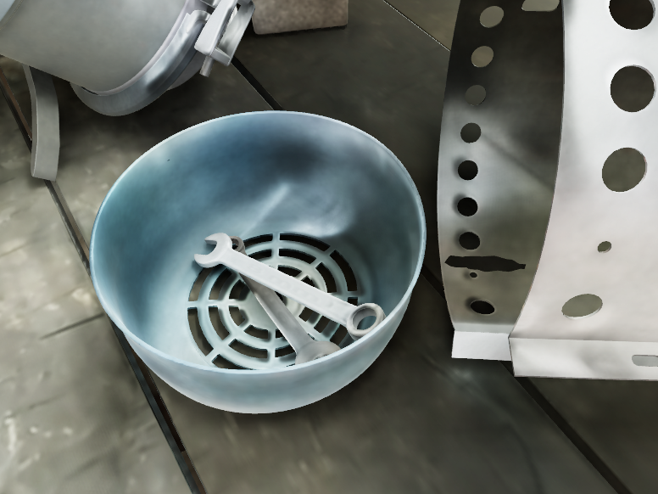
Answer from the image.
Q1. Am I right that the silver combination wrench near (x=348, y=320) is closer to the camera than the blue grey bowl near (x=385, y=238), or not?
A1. yes

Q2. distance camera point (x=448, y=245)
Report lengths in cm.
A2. approximately 30.0 cm

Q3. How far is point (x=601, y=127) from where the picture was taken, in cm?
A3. approximately 13.6 cm

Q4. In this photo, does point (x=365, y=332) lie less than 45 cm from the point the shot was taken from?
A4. yes

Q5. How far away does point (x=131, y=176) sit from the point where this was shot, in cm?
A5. approximately 24.6 cm

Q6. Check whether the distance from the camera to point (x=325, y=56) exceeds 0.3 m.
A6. yes

